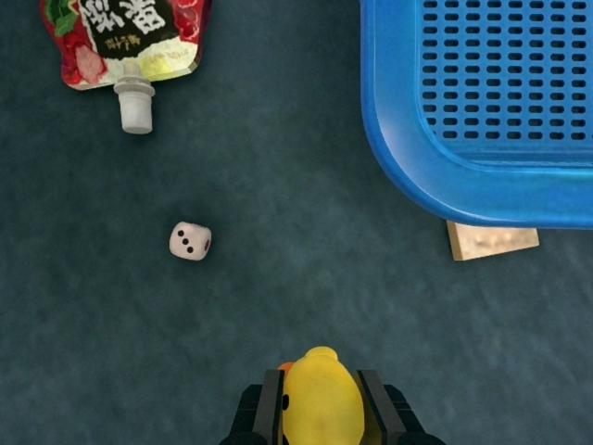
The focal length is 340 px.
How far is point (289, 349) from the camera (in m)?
0.197
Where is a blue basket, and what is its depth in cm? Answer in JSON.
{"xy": [423, 171], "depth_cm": 9.3}
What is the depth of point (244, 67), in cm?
19.9
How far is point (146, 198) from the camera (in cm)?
19.9
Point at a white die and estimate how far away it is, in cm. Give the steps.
Position in the image: (185, 247)
Edge pixels: (170, 236), (209, 246)
Size in pixels = sqrt((209 - 170)^2 + (246 - 236)^2) = 40 px
Actual size: about 2.1 cm
Depth = focal length * actual size / size in pixels = 340 * 2.1 / 40 = 17.9 cm
